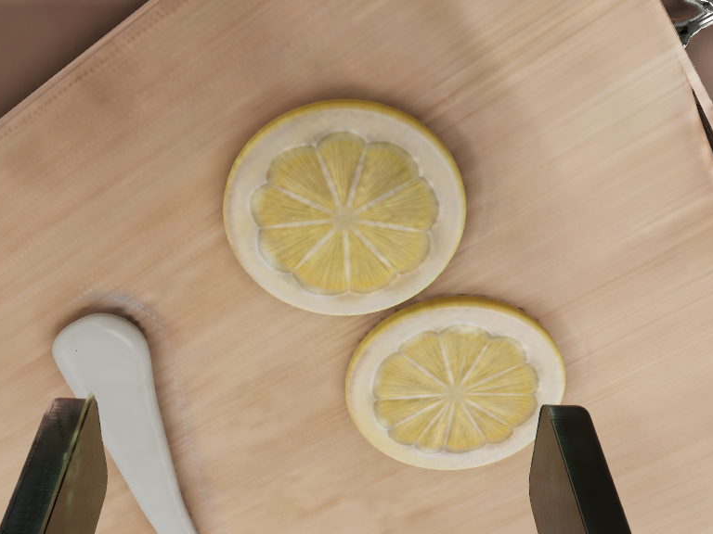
Would the tool's pointing direction hit within 3.9cm of the spot at pixel (19, 353)? No
Would the tool's pointing direction hit within 3.8cm of the grey knife seen at (126, 398)? No
Would the tool's pointing direction hit within 4cm of the spot at pixel (17, 395)? No
